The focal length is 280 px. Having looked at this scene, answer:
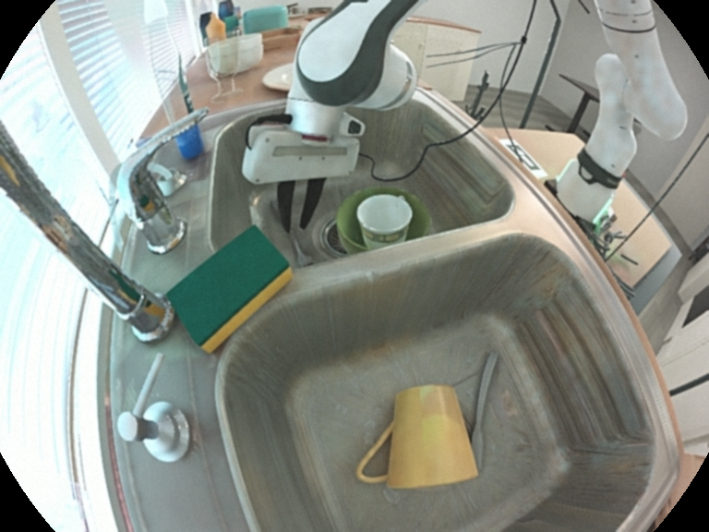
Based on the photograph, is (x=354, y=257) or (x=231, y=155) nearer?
(x=354, y=257)

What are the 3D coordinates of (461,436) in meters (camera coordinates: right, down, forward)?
(0.117, 0.188, 0.248)

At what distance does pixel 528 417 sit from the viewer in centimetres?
32.0

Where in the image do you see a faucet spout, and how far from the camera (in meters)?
(160,312), 0.195 meters

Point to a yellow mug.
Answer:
[424, 416]

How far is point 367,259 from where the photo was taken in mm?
249

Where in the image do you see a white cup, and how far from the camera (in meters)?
(386, 223), 0.486 meters

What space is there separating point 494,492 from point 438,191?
0.53 meters

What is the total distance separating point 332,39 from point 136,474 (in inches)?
16.24

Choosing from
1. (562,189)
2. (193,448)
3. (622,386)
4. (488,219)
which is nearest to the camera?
(193,448)

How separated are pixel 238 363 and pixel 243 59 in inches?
29.50

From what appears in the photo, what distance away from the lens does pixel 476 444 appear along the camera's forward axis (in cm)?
30.4

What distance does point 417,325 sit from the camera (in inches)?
14.88

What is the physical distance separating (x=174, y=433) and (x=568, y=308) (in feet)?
1.39

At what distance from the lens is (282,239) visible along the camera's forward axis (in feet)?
1.65

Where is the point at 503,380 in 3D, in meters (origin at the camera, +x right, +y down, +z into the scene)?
(0.230, 0.176, 0.358)

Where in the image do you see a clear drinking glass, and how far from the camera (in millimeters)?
(227, 42), 364 millimeters

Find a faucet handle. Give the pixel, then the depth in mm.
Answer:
(137, 192), 186 mm

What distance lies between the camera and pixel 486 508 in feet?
0.81

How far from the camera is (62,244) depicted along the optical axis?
0.331 ft

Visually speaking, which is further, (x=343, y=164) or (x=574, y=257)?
(x=343, y=164)

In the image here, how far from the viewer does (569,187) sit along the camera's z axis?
49.6cm
